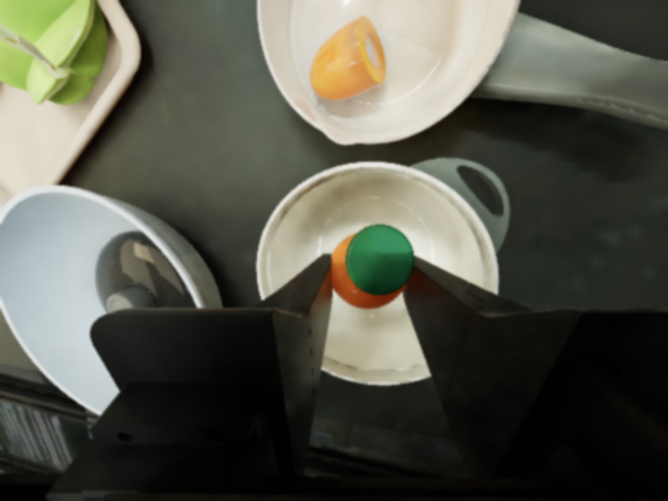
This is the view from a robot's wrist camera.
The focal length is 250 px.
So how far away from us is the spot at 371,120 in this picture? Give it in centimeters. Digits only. 15
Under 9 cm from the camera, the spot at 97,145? No.
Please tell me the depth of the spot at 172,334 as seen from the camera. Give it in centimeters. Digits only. 4
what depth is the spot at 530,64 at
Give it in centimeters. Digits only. 11
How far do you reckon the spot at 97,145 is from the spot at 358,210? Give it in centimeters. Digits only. 22
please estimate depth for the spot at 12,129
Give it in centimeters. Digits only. 21
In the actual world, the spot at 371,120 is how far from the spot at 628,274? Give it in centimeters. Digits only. 18
